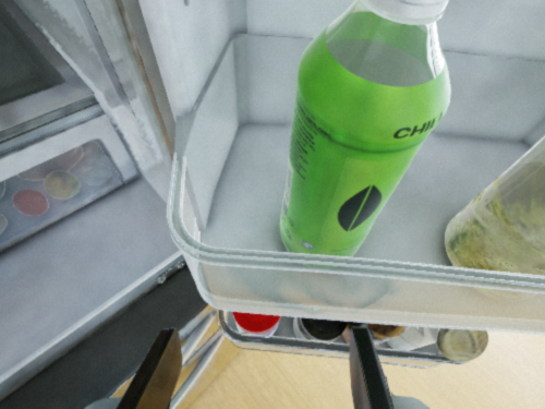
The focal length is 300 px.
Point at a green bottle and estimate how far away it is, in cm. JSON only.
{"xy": [372, 129], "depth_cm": 10.9}
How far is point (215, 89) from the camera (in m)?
0.217
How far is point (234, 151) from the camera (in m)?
0.294
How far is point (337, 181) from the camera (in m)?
0.139
